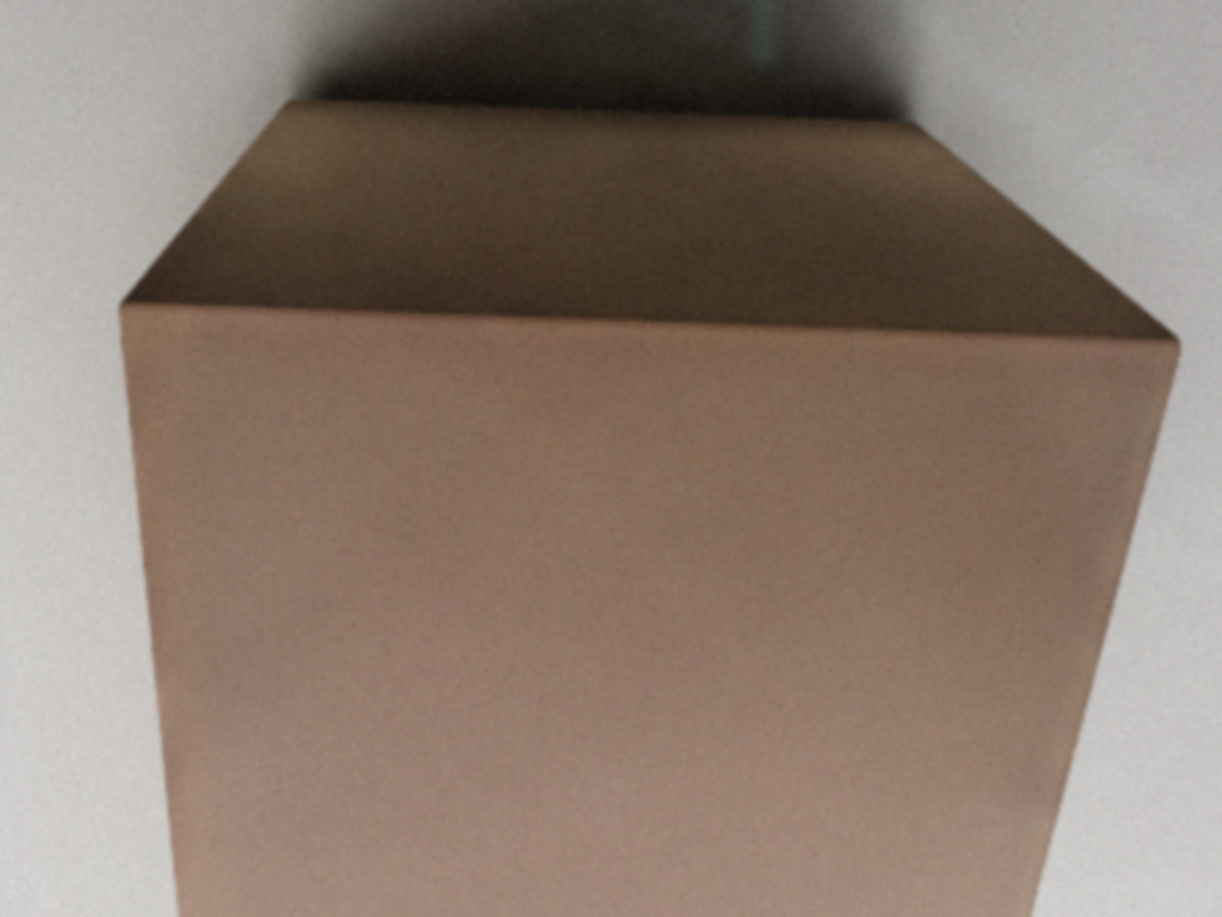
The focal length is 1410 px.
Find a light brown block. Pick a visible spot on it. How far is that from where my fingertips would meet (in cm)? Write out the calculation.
Where the fingertips would meet: pixel (508, 862), depth: about 9.5 cm
Light brown block: pixel (494, 667), depth: about 8.7 cm
Forward = object depth - fingertip depth = 8.7 - 9.5 = -0.8 cm
Right of the fingertips: about -0.1 cm
Down from the fingertips: about -1.4 cm
Distance = sqrt(forward^2 + right^2 + down^2) = sqrt((-0.8)^2 + (-0.1)^2 + (-1.4)^2) = 1.6 cm
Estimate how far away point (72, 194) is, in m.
0.13
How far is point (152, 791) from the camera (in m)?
0.17
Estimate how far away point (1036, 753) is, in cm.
8.9
